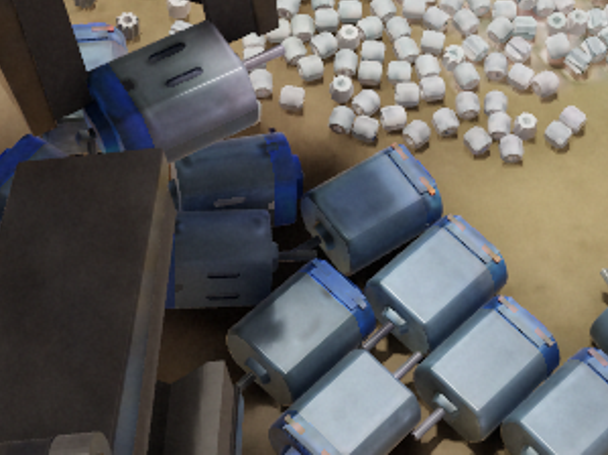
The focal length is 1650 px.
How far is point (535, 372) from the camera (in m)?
0.330
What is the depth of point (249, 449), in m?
0.326
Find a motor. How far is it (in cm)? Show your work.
Pixel: (196, 98)
Edge pixels: (87, 134), (284, 49)
Span in pixels = √((284 - 87)² + (134 - 49)²) = 215 px
True span ≈ 3.7 cm
Depth = focal length × true span / span in pixels = 1650 × 3.7 / 215 = 28.4 cm
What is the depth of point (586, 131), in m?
0.378
